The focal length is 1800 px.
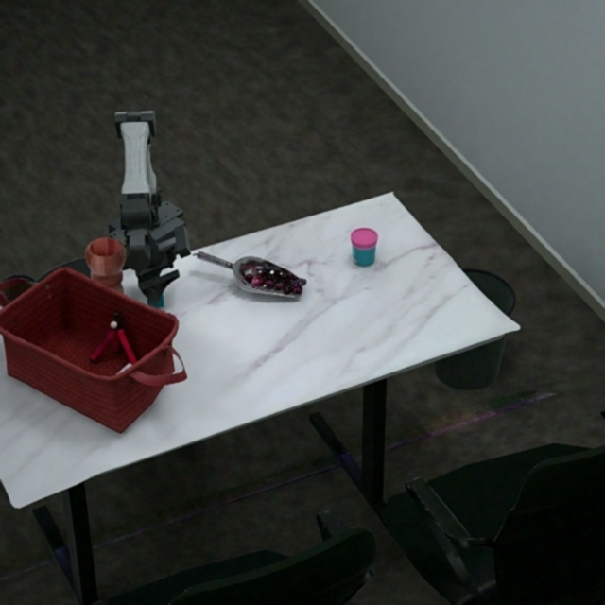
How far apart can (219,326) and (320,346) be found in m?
0.251

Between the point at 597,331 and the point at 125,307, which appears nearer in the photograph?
the point at 125,307

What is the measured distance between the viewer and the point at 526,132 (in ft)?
18.169

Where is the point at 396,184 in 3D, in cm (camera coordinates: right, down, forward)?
(31.0, -38.8, 595.3)

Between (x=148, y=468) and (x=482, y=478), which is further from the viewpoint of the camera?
(x=148, y=468)

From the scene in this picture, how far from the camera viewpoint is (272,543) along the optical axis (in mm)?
4734

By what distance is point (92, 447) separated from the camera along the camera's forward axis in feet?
13.079

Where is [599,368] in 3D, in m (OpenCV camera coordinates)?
(0.865, 0.191, 5.252)

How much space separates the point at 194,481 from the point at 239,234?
3.611 feet

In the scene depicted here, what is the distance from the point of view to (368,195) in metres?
5.910

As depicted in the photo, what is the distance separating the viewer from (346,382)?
4145mm

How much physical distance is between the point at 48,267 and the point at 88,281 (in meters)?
1.489

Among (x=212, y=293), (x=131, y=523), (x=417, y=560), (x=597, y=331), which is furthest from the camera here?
(x=597, y=331)

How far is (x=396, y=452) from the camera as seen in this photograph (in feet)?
16.375

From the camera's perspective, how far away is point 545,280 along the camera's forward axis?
5565 mm

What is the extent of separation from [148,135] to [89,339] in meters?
0.502

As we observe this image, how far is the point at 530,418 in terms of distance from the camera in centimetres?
509.2
